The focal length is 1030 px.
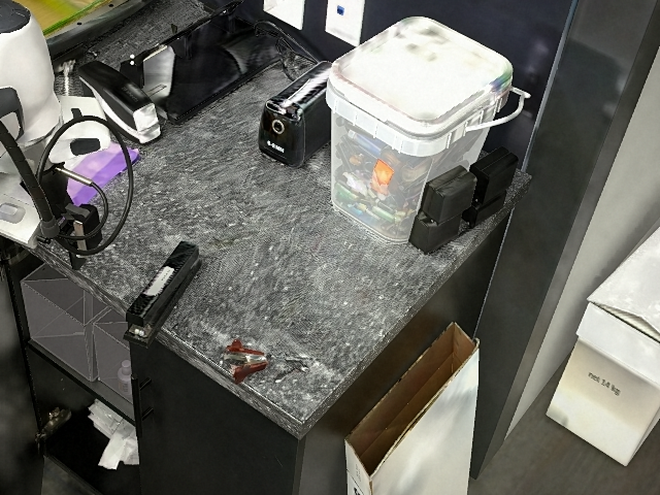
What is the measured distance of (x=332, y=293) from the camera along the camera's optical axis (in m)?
1.47

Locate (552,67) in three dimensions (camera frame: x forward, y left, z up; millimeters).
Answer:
(1532, -329, 267)

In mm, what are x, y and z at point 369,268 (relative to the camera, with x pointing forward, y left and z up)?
(1506, -58, -31)

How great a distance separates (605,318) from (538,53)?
75.8 cm

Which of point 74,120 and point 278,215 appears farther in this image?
point 278,215

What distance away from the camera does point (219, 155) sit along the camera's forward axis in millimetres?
1644

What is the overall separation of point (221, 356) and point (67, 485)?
96.9 cm

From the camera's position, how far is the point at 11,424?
1.73 m

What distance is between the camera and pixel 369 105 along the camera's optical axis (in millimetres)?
1384

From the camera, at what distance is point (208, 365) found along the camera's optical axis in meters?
1.38

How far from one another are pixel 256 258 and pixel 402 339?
26.0 cm

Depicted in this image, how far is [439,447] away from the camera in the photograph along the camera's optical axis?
5.623 feet

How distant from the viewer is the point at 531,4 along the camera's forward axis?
4.899 feet

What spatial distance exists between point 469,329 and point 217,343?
68.2 cm

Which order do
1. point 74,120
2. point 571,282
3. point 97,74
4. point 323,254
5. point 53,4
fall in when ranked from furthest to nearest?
point 571,282 > point 53,4 > point 97,74 > point 323,254 > point 74,120

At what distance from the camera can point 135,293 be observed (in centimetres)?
143.5

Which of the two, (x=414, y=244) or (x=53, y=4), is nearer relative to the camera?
(x=414, y=244)
